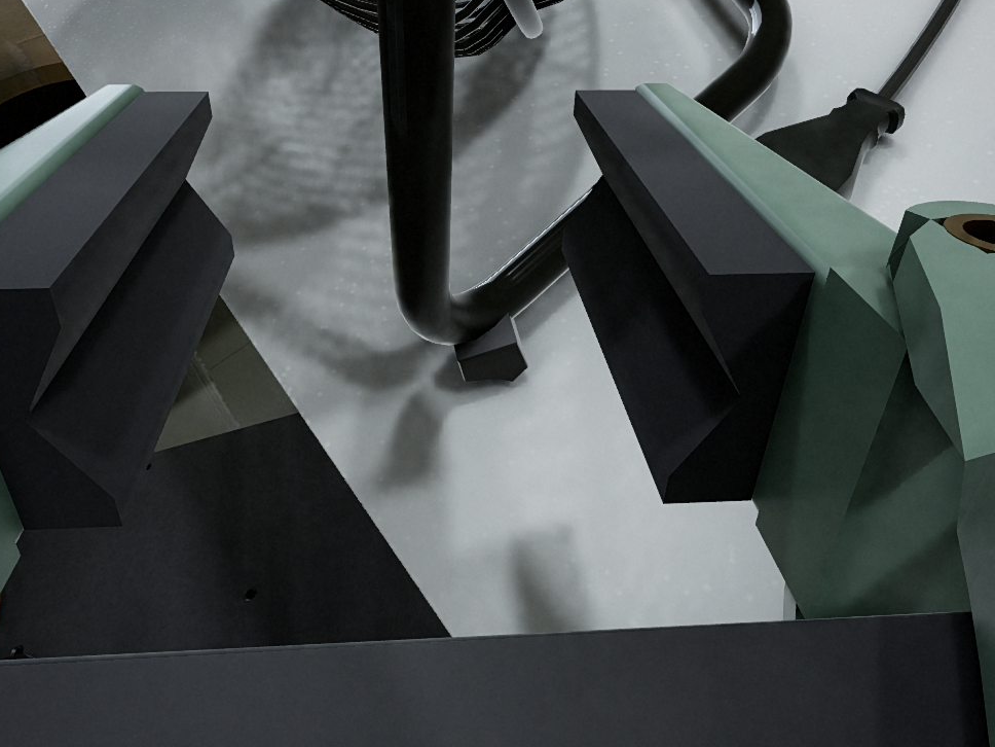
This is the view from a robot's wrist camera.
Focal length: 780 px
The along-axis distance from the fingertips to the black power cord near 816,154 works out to 8.0 cm.
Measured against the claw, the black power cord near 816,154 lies right.
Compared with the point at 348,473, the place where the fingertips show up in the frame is higher.
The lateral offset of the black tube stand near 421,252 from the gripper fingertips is 0.3 cm right.
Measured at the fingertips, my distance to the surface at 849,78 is 17.3 cm.
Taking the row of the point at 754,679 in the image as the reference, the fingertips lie above it.
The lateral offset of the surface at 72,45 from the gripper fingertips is 14.4 cm left.
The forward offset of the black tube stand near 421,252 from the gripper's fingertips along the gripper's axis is 3.3 cm.
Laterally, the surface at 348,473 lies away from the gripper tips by 1.6 cm left.
